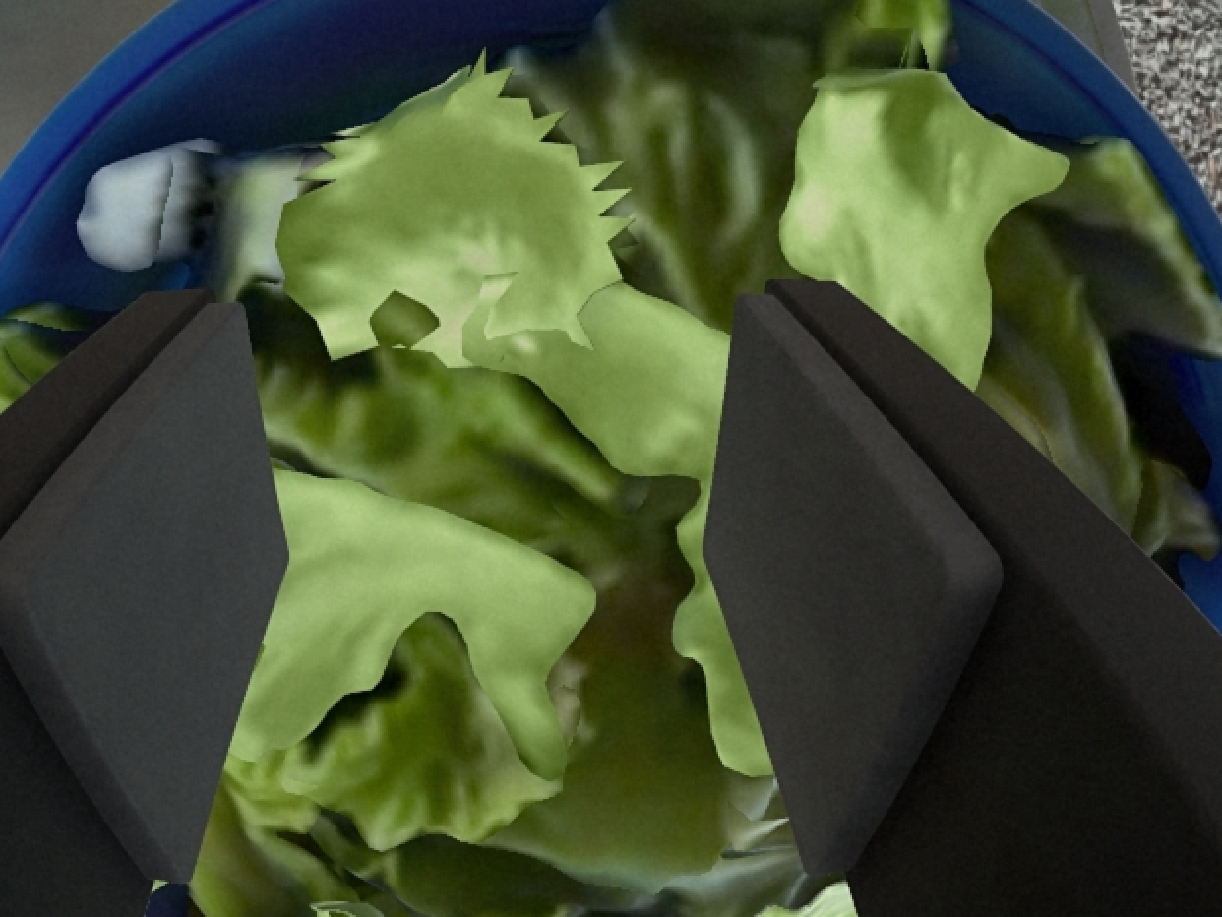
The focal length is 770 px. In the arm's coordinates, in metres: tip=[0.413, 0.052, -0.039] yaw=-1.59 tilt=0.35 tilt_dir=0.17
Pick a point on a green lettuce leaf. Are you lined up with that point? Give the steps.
Green lettuce leaf: pixel (319, 660)
Going straight down, the gripper lands at: (516, 386)
Gap right in the picture ≈ -0.029 m
Gap up in the picture ≈ -0.040 m
Picture right, in the arm's axes = (cos(yaw), sin(yaw)) = (cos(-1.59), sin(-1.59)) = (-0.019, -1.000)
Picture up, in the arm's axes = (-sin(yaw), cos(yaw)) = (1.000, -0.019)
Move = gap right × picture right + gap up × picture up = -0.029 × (-0.019, -1.000) + (-0.040) × (1.000, -0.019) = (-0.039, 0.030) m
Goal = tip + move = (0.413, 0.052) + (-0.039, 0.030) = (0.374, 0.082) m
Length of the move = √((-0.039)² + 0.030²) = 0.049 m
Lined up (within 0.02 m)? 0.049 ≥ 0.02, so no
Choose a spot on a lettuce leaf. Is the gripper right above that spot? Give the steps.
Lettuce leaf: pixel (878, 215)
Going straight down, the gripper lands at: (516, 386)
Gap right in the picture ≈ 0.054 m
Gap up in the picture ≈ 0.025 m
Picture right, in the arm's axes = (cos(yaw), sin(yaw)) = (cos(-1.59), sin(-1.59)) = (-0.019, -1.000)
Picture up, in the arm's axes = (-sin(yaw), cos(yaw)) = (1.000, -0.019)
Move = gap right × picture right + gap up × picture up = 0.054 × (-0.019, -1.000) + 0.025 × (1.000, -0.019) = (0.024, -0.054) m
Goal = tip + move = (0.413, 0.052) + (0.024, -0.054) = (0.437, -0.002) m
Length of the move = √(0.024² + (-0.054)²) = 0.059 m
Lined up (within 0.02 m)? 0.059 ≥ 0.02, so no
